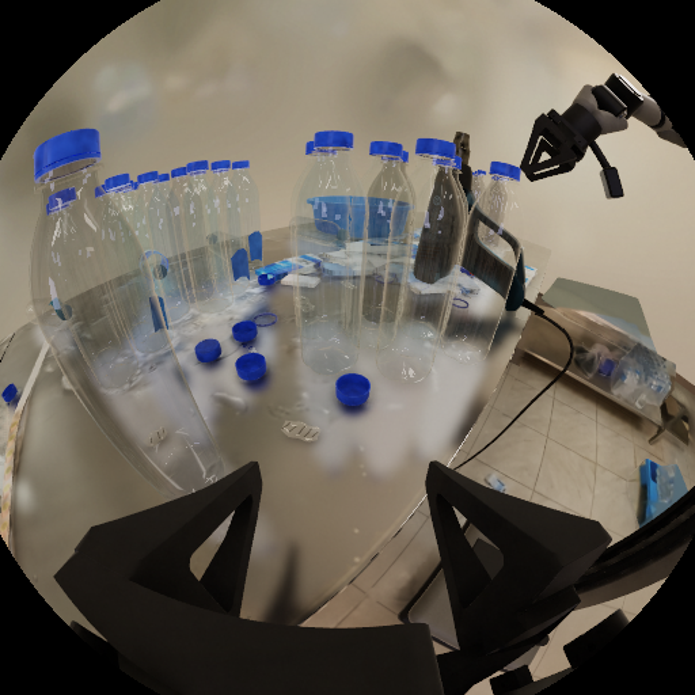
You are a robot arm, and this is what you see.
distance camera the point at (x=227, y=543)

7.4cm

Find which of the point at (x=458, y=502) and the point at (x=509, y=168) lies farther from the camera.

the point at (x=509, y=168)

Which of these two is further from the camera: the plain water bottle at pixel (x=209, y=211), the clear water bottle at pixel (x=71, y=284)?

the plain water bottle

10cm — is the loose blue cap at pixel (x=359, y=387) closer than that to the camera? Reply YES or NO.

NO

I'm wondering how far the clear water bottle at pixel (x=71, y=284) is from the point at (x=553, y=129).

42.9cm

Between the point at (x=479, y=574) and the point at (x=257, y=487), what's closest to the camera?

the point at (x=479, y=574)

Measured from the camera, is the point at (x=553, y=129) farther than the point at (x=464, y=177)? Reply YES or NO.

NO

